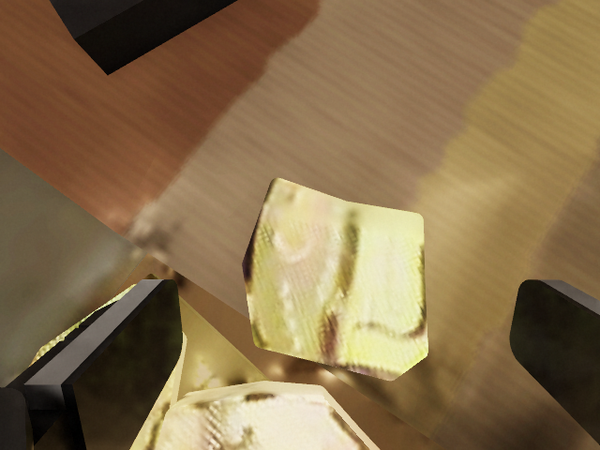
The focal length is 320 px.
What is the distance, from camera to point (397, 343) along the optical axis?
0.110 m

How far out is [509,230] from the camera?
128mm

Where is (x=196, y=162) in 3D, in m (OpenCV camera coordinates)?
(-0.044, -0.026, 0.135)

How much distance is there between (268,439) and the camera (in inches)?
3.92

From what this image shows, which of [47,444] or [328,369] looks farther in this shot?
[328,369]

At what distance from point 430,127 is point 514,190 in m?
0.042

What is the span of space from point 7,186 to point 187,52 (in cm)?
9.7

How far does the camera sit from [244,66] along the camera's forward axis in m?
0.143

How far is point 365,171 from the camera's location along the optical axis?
0.133 meters

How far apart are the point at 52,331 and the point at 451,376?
0.154 metres

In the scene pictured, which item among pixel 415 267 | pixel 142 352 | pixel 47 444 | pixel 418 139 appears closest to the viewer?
pixel 47 444

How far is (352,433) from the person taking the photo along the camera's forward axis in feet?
0.332

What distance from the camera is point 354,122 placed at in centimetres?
13.7

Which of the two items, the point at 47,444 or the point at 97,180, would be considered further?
the point at 97,180

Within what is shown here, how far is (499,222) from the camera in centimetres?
12.8

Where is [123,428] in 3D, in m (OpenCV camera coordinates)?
(-0.031, 0.035, 0.056)

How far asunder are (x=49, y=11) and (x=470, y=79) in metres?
0.195
